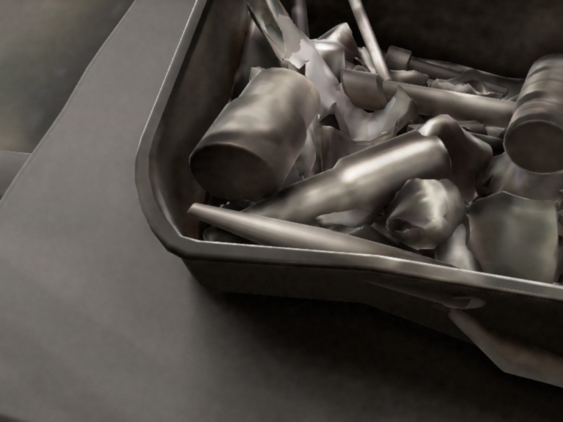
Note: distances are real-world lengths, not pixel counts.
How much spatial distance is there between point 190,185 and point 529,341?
89 millimetres

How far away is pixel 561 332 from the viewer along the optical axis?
190 millimetres

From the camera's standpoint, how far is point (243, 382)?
21.2cm

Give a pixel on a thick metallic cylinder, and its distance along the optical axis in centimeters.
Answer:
[531, 128], 18.4 centimeters

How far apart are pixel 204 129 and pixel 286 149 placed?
31 millimetres

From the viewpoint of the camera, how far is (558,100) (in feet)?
0.651

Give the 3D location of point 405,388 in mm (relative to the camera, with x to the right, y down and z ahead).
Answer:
(30, 43, 212)

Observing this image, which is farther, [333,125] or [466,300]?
[333,125]

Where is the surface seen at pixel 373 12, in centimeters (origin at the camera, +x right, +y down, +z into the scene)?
(2.7, -5.8, 25.4)

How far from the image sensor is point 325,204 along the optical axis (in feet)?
0.645

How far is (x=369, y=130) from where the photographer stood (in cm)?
22.8

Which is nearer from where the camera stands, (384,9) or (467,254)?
(467,254)

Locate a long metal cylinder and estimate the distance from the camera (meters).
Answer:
(371, 98), 0.226 meters

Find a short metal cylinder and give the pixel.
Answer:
[259, 134]

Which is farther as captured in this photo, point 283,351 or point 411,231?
point 283,351

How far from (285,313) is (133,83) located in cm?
9.2

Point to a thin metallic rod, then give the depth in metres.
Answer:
(376, 61), 0.240 metres

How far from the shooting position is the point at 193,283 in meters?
0.227

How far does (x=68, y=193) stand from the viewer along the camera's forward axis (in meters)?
0.243

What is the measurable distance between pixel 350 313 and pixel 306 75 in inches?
2.47

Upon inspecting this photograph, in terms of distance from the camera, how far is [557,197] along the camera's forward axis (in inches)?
8.28
